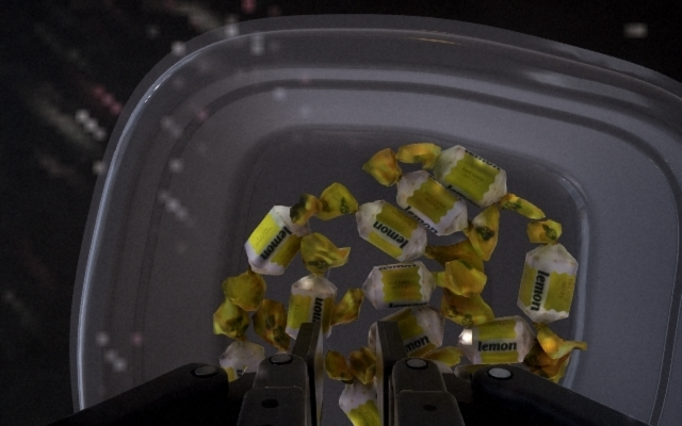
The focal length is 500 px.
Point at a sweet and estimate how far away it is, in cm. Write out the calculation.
Position in the image: (303, 302)
Edges: (293, 283), (336, 292)
Span in pixels = sqrt((336 - 293)^2 + (292 - 283)^2) = 44 px
True span: about 1.6 cm
Depth = focal length * true span / span in pixels = 500 * 1.6 / 44 = 18.2 cm
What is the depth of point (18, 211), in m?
0.195
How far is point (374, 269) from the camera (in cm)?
17.4
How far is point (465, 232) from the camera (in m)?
0.173
